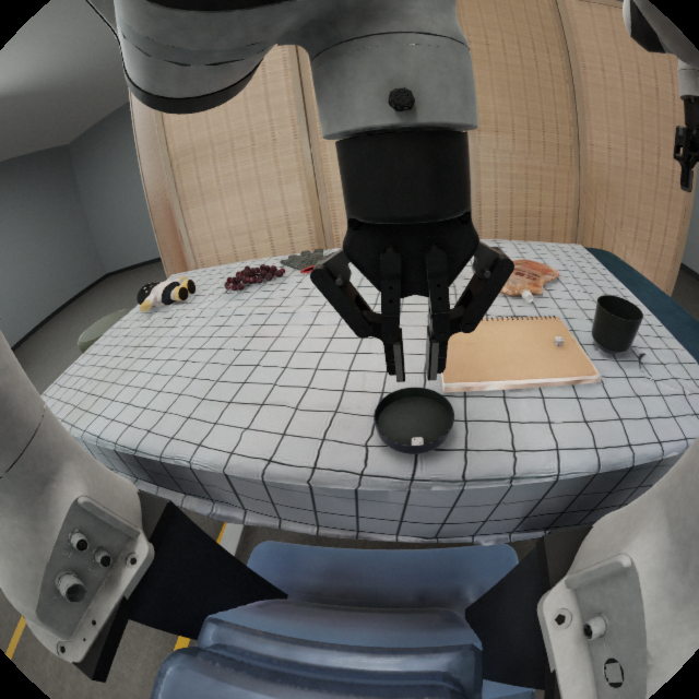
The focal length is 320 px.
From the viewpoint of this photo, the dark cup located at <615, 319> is 31.0 cm away.
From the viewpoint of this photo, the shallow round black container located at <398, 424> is 31.5 cm away.
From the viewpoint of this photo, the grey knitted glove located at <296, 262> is 77.2 cm away.
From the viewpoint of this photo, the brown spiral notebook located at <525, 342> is 38.6 cm away.
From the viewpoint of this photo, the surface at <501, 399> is 32.5 cm away.
